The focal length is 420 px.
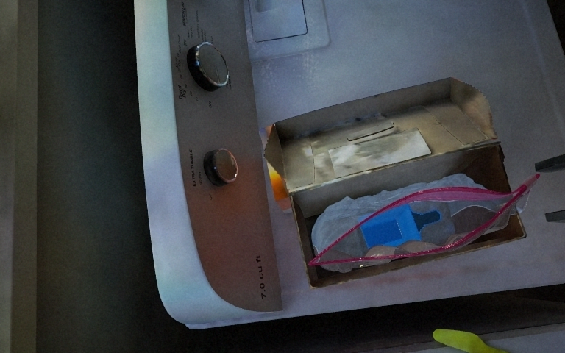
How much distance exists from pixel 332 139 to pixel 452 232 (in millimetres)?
233

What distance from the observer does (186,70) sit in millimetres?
591

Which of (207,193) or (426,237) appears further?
(426,237)

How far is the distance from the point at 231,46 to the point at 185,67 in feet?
0.435

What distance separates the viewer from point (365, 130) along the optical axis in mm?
511

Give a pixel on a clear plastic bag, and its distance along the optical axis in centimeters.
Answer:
(456, 207), 58.0 centimeters

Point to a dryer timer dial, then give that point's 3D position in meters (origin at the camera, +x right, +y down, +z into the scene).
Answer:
[212,61], at (-0.100, -0.166, 0.610)

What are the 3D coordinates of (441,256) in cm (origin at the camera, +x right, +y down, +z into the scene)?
(16.5, 8.3, 43.9)

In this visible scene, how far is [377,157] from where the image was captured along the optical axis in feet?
1.535

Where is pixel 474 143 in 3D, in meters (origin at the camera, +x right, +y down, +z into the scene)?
(0.205, -0.036, 0.450)

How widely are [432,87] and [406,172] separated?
11.0 cm

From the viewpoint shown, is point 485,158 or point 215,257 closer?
point 485,158

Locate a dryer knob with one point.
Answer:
(218, 168)

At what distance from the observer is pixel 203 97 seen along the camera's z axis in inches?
23.92

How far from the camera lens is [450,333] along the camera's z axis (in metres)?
0.603

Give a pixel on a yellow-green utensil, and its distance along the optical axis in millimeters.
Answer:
[458,340], 600 millimeters

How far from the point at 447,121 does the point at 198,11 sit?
15.87 inches

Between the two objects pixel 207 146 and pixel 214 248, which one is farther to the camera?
pixel 207 146

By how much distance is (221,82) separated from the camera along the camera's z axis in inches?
24.31

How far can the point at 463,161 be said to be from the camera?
50.4cm

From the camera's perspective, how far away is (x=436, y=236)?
0.597 m
